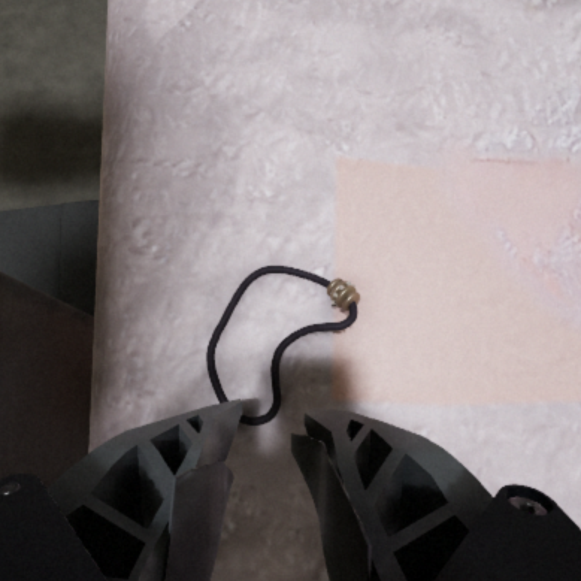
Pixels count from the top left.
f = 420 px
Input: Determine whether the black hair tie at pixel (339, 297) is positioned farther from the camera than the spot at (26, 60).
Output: no
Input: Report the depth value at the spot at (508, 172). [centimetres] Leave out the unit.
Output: 19.2
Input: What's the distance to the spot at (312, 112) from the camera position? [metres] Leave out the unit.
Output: 0.197
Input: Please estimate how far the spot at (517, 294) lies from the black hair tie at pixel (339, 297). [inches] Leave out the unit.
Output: 3.0
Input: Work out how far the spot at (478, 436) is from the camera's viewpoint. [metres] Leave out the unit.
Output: 0.163
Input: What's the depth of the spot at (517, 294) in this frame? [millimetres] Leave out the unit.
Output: 176
